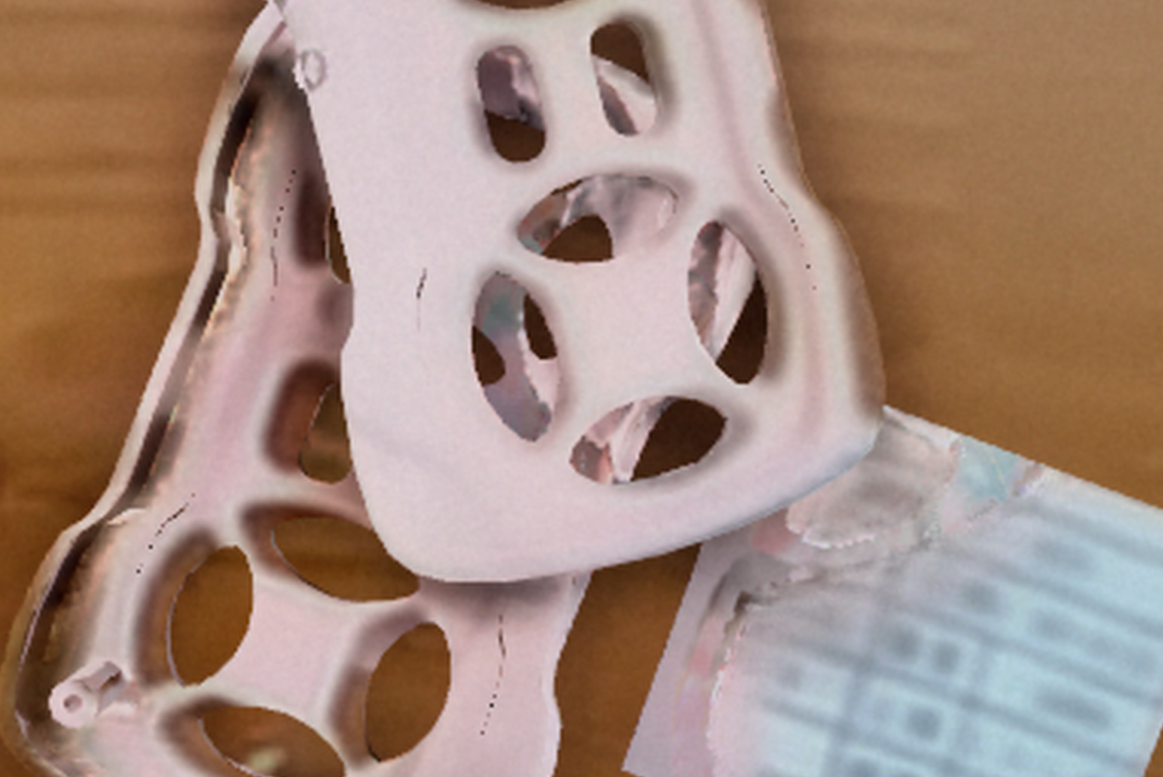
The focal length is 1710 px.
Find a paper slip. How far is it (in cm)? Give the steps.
Position in the image: (1015, 696)
Endpoints: (694, 567), (1156, 745)
Size in pixels = √((1156 - 694)² + (745 - 567)²) = 495 px
Physical size ≈ 5.1 cm
Depth = focal length · physical size / size in pixels = 1710 · 5.1 / 495 = 17.6 cm
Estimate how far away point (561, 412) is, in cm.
15.9
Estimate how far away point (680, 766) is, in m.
0.179
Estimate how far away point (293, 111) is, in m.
0.174
